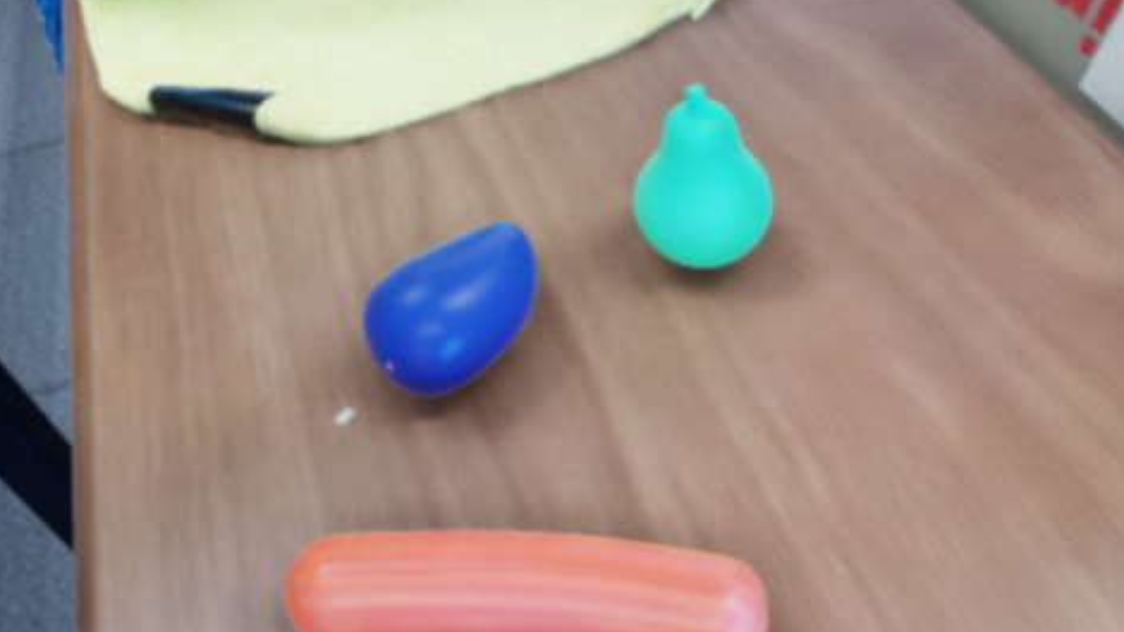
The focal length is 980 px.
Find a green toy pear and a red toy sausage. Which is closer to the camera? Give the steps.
Green toy pear: pixel (694, 173), depth ≈ 27.6 cm
Red toy sausage: pixel (536, 578), depth ≈ 21.7 cm
Compare the depths: 21.7 < 27.6
Answer: red toy sausage
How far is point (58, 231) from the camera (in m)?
1.350
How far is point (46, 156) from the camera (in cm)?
145.8
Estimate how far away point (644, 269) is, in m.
0.310
